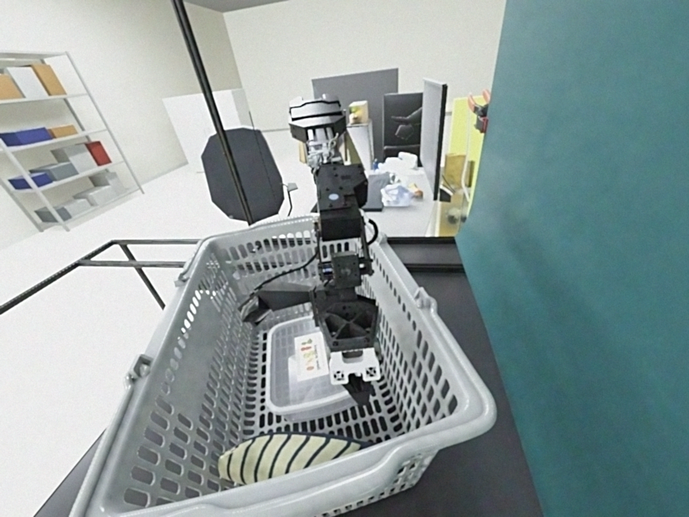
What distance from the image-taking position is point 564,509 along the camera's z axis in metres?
0.316

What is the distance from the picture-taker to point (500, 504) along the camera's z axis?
0.360 metres

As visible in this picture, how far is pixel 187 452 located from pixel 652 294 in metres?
0.480

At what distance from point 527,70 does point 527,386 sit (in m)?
0.516

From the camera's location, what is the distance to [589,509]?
288 mm

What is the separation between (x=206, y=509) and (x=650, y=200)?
0.416m

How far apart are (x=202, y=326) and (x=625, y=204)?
53.4 cm

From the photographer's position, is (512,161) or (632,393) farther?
(512,161)

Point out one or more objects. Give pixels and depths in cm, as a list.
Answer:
- grey shopping basket [299,489]: 19.4 cm
- plastic bag [390,197]: 118.0 cm

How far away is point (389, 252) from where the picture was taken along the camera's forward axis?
16.96 inches

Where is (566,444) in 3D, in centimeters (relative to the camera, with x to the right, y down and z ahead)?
(26.9, 22.5, 32.9)

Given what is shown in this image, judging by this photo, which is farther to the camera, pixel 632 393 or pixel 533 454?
pixel 533 454

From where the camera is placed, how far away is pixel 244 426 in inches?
18.01

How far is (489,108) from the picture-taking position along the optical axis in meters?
0.651

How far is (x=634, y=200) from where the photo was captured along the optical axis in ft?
0.799

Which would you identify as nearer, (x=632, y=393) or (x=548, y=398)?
(x=632, y=393)

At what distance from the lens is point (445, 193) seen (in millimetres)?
1264

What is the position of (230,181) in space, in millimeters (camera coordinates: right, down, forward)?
(-623, -421, 1487)
